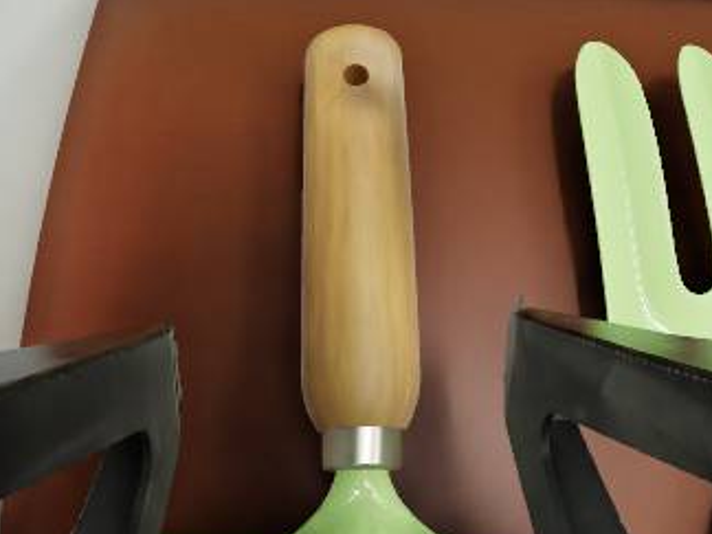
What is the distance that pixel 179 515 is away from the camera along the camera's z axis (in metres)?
0.12

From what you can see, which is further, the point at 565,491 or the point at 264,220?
the point at 264,220

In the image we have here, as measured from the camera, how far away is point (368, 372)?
0.366ft

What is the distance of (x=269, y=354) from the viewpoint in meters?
0.13

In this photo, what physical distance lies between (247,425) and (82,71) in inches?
3.91

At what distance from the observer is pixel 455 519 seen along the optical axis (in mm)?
123

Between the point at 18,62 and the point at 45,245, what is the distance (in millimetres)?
41

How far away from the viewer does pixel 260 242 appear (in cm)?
14.3

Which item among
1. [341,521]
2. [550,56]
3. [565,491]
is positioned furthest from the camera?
[550,56]

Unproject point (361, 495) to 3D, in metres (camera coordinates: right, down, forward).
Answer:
(0.001, 0.039, 0.110)

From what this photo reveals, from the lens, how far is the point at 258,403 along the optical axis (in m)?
0.13

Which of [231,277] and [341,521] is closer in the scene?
[341,521]

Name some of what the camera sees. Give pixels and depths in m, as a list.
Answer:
- green hand fork (623, 126): 0.141 m

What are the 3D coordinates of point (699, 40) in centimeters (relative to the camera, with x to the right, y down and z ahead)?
(10.0, -6.2, 16.8)

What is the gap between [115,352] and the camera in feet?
0.21

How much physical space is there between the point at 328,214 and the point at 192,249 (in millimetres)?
36

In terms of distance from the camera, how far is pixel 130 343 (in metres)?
0.07

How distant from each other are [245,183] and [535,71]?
7.8 cm
